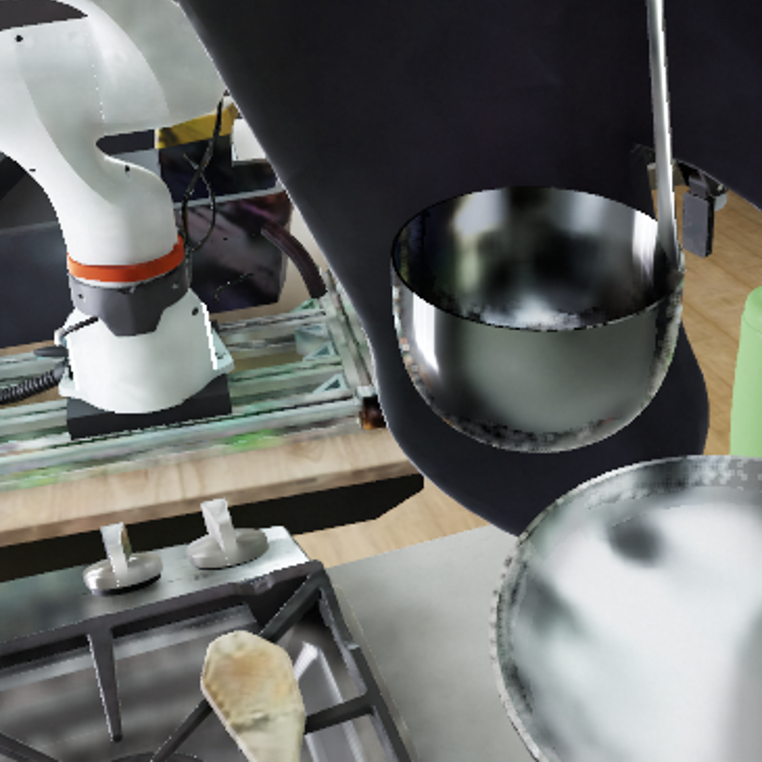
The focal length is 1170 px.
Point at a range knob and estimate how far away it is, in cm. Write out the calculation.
Pixel: (213, 552)
Edges: (227, 511), (227, 567)
Size in the image = 567 − 511 = 56 px
True size ≈ 3.7 cm
Depth = focal length × true size / size in the image = 1170 × 3.7 / 56 = 77.3 cm
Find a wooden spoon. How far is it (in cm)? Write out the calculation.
Pixel: (270, 692)
Edges: (215, 711), (298, 687)
Size in the image = √((298 − 215)² + (711 − 687)²) = 86 px
True size ≈ 4.6 cm
Depth = focal length × true size / size in the image = 1170 × 4.6 / 86 = 62.6 cm
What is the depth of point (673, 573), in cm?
17.8
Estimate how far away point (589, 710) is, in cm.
15.7
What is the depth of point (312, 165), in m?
0.322
